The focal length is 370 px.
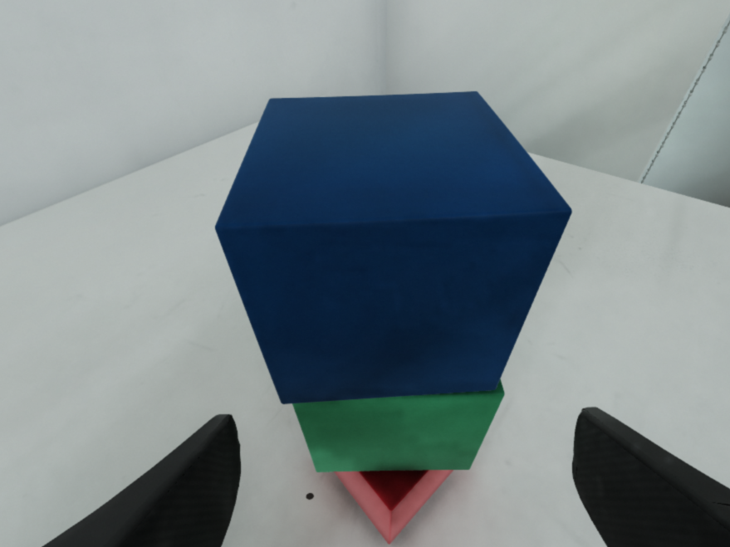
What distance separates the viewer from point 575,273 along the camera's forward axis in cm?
25.0

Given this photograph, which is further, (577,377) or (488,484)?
(577,377)

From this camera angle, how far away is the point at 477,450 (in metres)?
0.11

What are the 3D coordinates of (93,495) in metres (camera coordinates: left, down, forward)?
(0.116, 0.095, 0.164)

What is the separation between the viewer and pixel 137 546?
0.206ft

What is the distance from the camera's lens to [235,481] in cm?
10.0

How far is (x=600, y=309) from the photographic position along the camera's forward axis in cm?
22.7

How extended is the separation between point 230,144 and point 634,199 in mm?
403

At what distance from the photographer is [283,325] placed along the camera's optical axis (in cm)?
6.5

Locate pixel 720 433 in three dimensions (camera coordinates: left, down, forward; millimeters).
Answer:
(-169, 76, 172)

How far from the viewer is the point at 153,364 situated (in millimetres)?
209

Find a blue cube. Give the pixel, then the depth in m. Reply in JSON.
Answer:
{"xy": [320, 202], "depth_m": 0.053}

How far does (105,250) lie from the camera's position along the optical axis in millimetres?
282

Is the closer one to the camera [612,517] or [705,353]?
[612,517]

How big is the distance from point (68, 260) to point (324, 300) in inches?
11.80

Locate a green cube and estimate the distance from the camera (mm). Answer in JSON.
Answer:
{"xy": [347, 428], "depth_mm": 97}

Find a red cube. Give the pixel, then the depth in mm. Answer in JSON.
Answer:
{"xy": [374, 497], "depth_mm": 120}

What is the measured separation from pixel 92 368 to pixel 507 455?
22.1cm

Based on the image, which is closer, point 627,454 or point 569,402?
point 627,454

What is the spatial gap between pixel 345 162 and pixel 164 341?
204 mm
